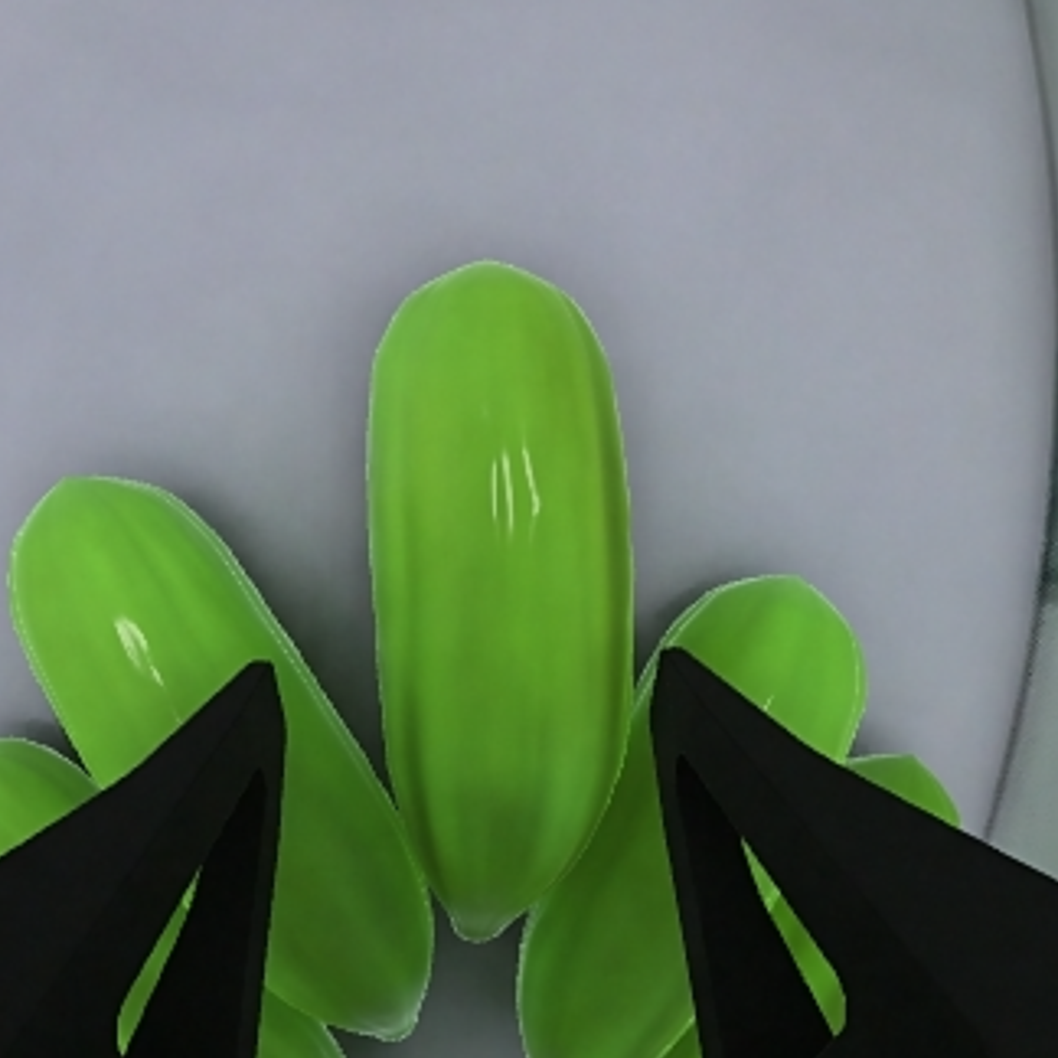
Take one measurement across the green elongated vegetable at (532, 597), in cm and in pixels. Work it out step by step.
Physical size ~ 4.5 cm
Endpoints: (373, 606), (633, 592)
Size in the image = sqrt((633 - 373)**2 + (606 - 592)**2) = 260 px
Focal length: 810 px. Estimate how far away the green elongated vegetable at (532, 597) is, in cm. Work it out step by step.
Depth = focal length * physical size / size in the image = 810 * 4.5 / 260 = 14.0 cm
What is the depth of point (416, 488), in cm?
13.1
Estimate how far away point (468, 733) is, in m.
0.125
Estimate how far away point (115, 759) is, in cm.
11.8
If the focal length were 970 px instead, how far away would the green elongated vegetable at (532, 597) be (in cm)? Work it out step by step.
Depth = focal length * physical size / size in the image = 970 * 4.5 / 260 = 16.8 cm
